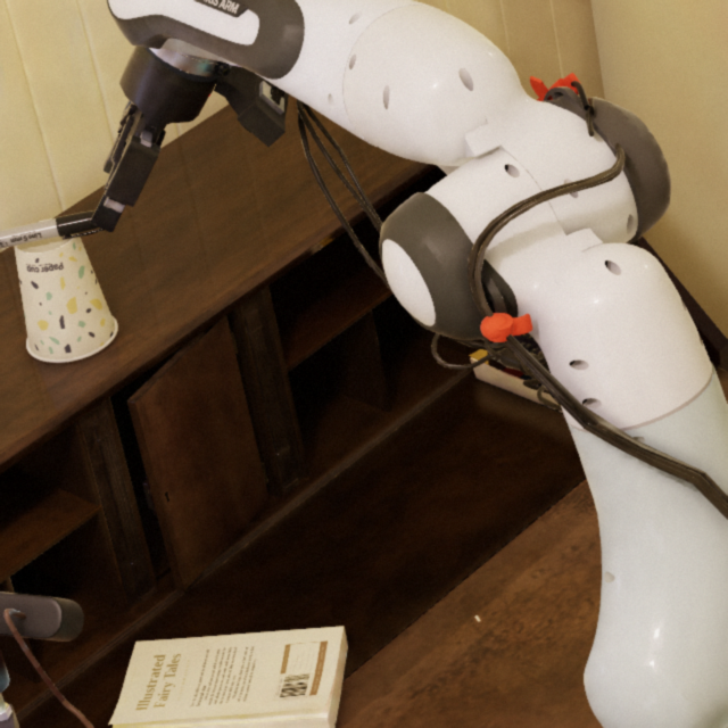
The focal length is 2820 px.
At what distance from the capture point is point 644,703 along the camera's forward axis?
1.954 meters

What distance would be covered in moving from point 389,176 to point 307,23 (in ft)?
2.342

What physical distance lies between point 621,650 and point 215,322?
2.602 feet

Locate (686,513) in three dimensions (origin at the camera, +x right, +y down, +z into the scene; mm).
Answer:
(223, 103, 1951)

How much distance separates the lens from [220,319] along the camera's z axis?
8.710 feet

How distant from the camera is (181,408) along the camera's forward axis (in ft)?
8.655

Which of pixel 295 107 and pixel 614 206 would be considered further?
pixel 295 107

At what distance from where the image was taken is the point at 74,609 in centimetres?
198.6

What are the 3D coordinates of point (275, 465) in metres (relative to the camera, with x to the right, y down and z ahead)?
(-0.087, 0.100, 2.779)

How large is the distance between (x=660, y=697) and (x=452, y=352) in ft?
3.433

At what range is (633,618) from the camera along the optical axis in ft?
6.459

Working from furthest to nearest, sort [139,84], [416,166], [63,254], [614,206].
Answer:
1. [416,166]
2. [63,254]
3. [139,84]
4. [614,206]

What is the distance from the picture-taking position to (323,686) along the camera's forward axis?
251.0 centimetres

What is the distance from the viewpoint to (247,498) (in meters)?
2.760

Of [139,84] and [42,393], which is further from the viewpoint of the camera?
[42,393]

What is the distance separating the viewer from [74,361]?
2599 mm

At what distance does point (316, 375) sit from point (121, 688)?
0.482 m
